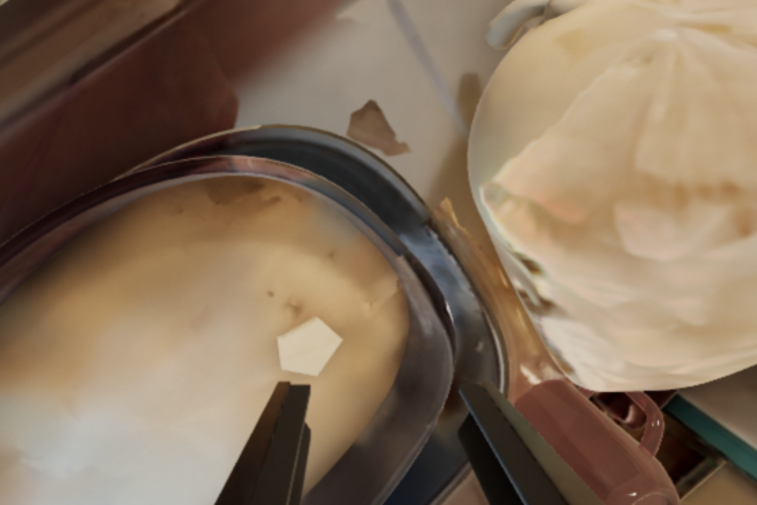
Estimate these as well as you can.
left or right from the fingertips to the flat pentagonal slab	left
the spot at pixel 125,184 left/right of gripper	left
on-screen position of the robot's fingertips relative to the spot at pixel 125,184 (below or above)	below
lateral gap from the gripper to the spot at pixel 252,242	71 millimetres to the left
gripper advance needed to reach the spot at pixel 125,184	27 millimetres
